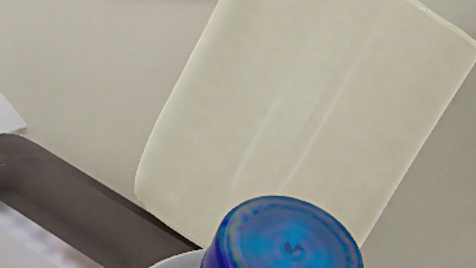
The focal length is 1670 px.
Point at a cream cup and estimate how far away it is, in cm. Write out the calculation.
Pixel: (284, 100)
Edge pixels: (188, 59), (406, 171)
Apparent size = √((406 − 188)² + (171 − 59)²) = 245 px
Actual size ≈ 8.3 cm
Distance = focal length × actual size ÷ apparent size = 1670 × 8.3 ÷ 245 = 56.6 cm
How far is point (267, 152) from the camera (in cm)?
54.0
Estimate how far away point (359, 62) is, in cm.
54.0
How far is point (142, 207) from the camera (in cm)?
58.4
